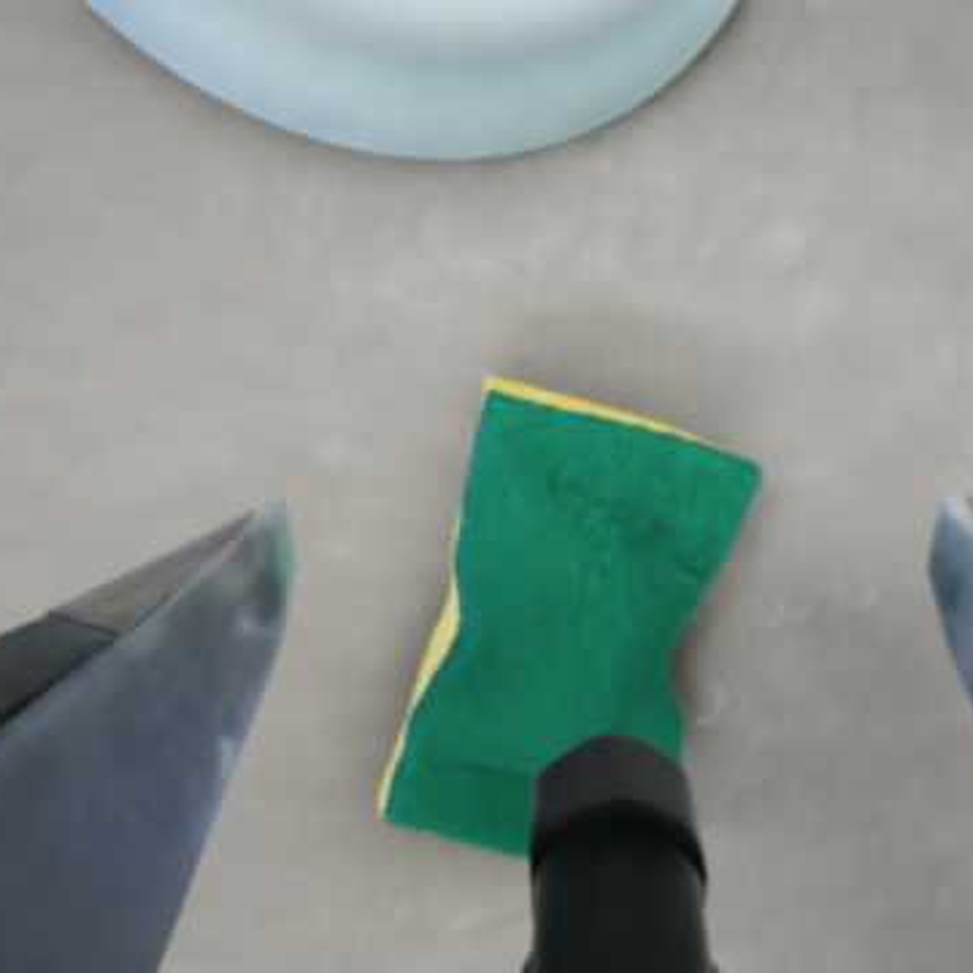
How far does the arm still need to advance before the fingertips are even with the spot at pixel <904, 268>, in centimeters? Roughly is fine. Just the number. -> 16
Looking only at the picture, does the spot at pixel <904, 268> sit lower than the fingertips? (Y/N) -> N
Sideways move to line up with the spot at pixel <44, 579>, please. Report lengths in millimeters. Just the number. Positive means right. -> -121
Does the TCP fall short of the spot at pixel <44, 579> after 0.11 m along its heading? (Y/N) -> N
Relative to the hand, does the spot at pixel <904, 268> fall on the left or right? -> right
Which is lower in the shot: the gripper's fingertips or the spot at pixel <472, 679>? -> the spot at pixel <472, 679>
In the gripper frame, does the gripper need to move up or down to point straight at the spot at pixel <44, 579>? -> down
